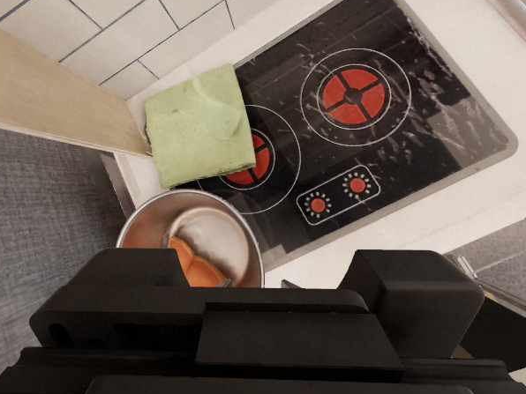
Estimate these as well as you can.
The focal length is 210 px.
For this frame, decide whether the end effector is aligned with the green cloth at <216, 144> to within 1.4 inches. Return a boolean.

False

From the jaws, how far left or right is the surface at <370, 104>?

Right: 3.9 inches

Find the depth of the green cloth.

~8.0 inches

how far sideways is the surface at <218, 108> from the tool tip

Left: 1.5 inches

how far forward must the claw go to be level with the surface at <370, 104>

~3.5 inches

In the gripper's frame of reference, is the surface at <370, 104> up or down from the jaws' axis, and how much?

Up: 4.6 inches

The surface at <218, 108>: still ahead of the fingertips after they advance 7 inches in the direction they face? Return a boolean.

False

